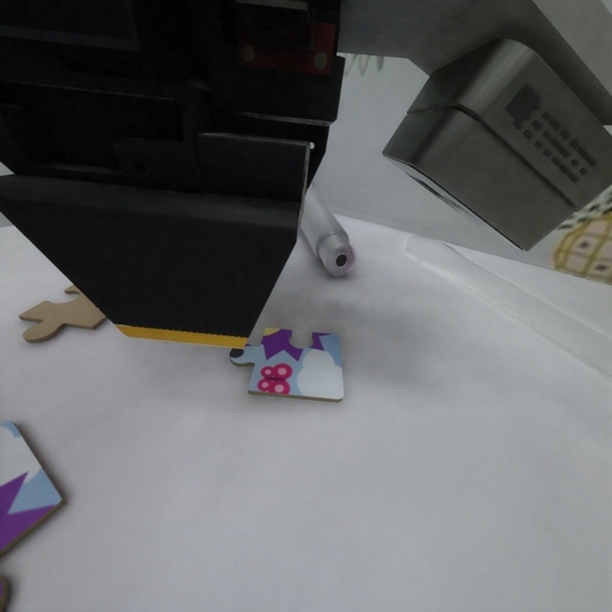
**Question:** Is the silver tapered cylinder near [333, 252] more than 0.09 m from where the picture was taken? Write 1 for yes and 0 for no.
**Answer:** 1

**Question:** Give me the range from the camera to the spot at pixel [229, 311]. (Unit: m)
**Answer:** ~0.061 m.

**Question:** The spot at pixel [265, 124] vs the spot at pixel [411, 127], which is nearer the lens?
**Answer:** The spot at pixel [411, 127].

**Question:** Where along the depth axis is the spot at pixel [309, 101], counting from the camera (m)?
**Answer:** ~0.045 m.

**Question:** Looking at this photo, is the spot at pixel [133, 261] farther from the camera than the spot at pixel [287, 340]? Write 1 for yes and 0 for no.
**Answer:** 0

**Question:** i need the depth for the spot at pixel [266, 376]
(Unit: m)
**Answer:** ~0.114 m.

